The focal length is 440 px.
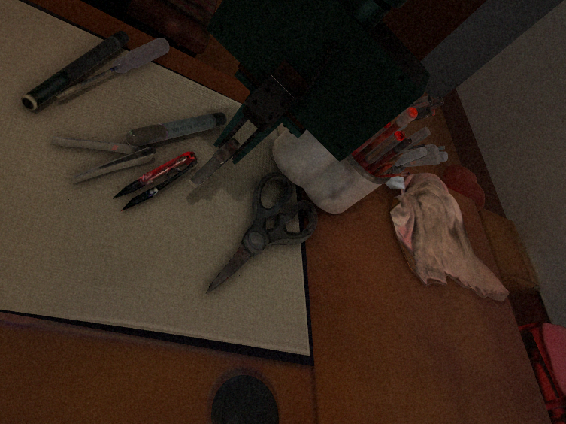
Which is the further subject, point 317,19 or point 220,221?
point 220,221

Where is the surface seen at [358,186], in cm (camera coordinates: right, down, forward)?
(8.5, -2.8, 49.3)

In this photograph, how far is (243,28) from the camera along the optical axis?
0.328 metres

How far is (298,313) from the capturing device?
1.425 ft

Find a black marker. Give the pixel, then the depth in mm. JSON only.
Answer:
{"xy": [64, 80], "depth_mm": 394}

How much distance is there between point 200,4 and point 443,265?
0.947 meters

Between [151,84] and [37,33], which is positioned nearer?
[37,33]

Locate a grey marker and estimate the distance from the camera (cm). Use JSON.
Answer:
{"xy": [209, 118], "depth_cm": 47.5}

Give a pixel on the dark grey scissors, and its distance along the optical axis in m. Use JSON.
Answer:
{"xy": [277, 234], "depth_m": 0.457}

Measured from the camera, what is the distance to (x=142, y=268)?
1.189ft

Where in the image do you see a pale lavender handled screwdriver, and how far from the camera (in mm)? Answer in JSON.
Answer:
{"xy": [128, 61], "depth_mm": 448}

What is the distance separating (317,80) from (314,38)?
30 mm

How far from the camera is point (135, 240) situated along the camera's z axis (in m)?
0.372

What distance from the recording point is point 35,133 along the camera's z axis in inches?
14.46

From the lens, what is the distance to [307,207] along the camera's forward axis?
509 millimetres

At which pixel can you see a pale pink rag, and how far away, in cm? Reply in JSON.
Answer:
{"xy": [438, 217], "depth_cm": 61.6}

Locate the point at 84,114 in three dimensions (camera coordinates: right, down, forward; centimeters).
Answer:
(-18.3, -9.0, 40.5)

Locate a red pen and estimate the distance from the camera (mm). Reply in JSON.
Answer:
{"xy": [401, 122], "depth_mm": 395}

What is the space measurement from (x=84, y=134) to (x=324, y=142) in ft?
0.707

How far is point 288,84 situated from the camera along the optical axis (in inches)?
13.32

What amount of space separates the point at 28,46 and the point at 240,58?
0.705ft

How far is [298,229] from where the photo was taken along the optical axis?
1.626ft

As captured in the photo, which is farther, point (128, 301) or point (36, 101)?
point (36, 101)
